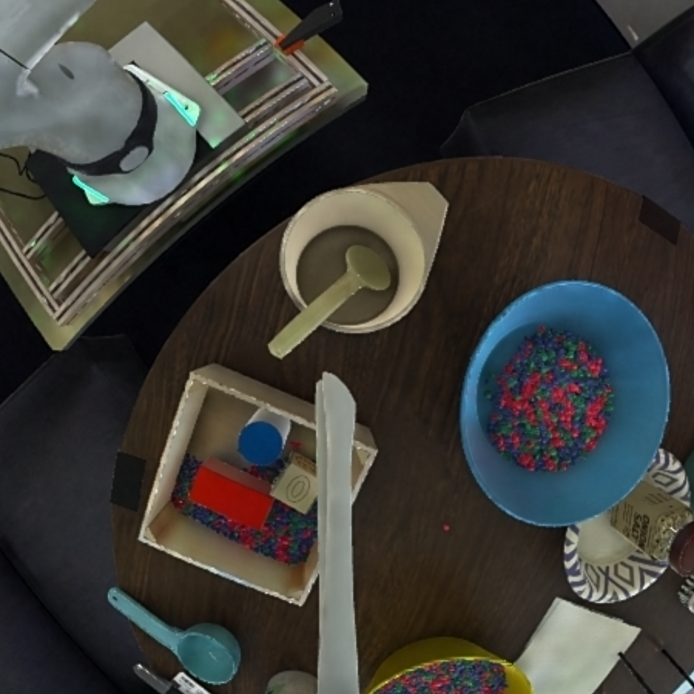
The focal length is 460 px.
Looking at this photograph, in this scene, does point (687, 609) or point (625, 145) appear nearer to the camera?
point (687, 609)

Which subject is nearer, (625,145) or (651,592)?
(651,592)

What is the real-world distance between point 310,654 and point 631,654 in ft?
1.260

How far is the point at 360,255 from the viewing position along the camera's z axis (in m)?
0.319

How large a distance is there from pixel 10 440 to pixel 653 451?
131.0cm

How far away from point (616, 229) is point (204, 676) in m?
0.548

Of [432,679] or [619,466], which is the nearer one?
[619,466]

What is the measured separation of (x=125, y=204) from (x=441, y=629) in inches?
24.19

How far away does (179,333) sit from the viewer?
1.113ft

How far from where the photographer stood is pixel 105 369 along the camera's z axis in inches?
40.23

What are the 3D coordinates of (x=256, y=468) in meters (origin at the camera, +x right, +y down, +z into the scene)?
(-0.071, 0.093, 0.342)

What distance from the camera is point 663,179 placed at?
100.7cm

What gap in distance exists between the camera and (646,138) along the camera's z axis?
1004 mm

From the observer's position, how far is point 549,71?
1.363 meters

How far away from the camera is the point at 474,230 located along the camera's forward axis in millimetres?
344

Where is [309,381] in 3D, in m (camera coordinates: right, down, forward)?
(-0.029, 0.026, 0.345)

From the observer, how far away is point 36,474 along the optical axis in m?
0.962
